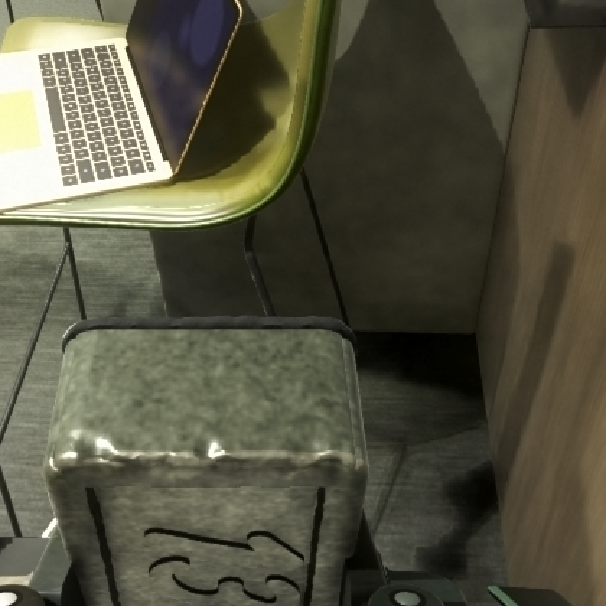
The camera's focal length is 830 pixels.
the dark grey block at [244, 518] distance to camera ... 0.14 m
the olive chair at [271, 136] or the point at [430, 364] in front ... The olive chair at [271, 136]
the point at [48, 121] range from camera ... 0.96 m
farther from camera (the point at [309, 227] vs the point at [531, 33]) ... The point at [309, 227]
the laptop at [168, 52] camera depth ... 0.94 m
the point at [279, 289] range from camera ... 1.63 m
